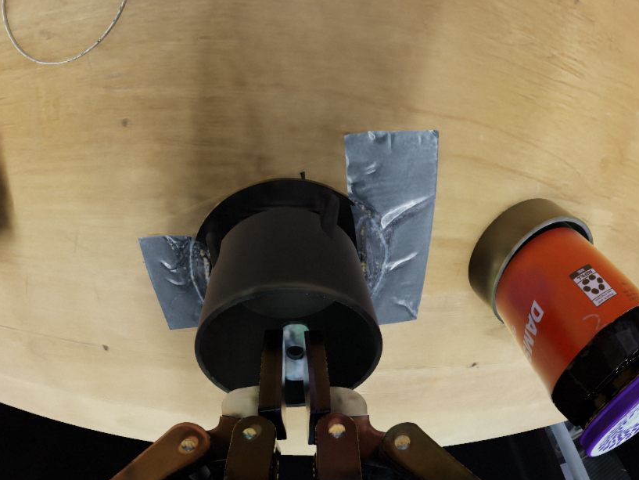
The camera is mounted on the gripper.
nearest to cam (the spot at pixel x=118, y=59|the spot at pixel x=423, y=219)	The spot at pixel x=118, y=59.
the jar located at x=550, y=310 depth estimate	14 cm.
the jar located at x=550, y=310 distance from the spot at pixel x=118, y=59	23 cm.
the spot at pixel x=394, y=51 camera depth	14 cm.
